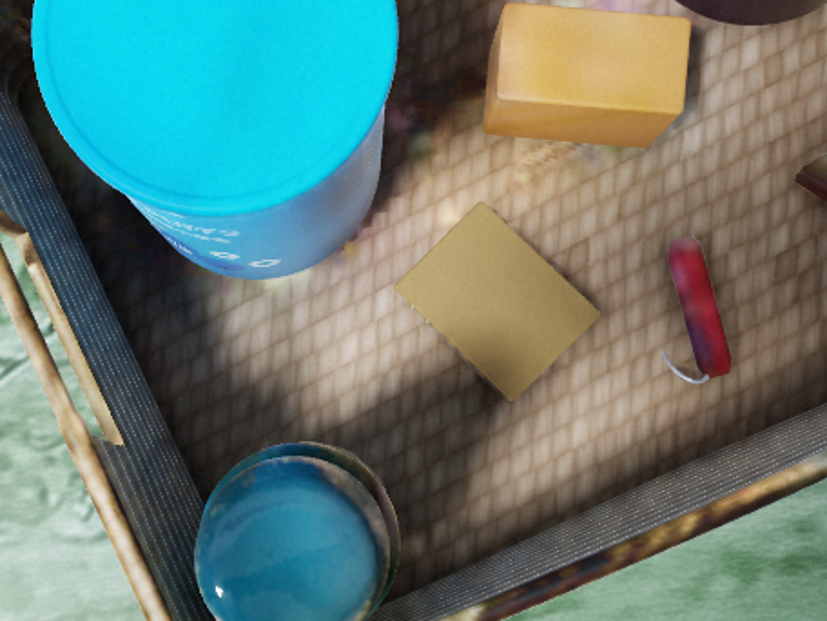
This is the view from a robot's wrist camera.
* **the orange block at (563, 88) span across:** 7 cm.
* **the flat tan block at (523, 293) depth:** 38 cm.
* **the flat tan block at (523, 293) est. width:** 6 cm.
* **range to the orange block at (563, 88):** 34 cm.
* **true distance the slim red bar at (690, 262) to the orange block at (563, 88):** 8 cm.
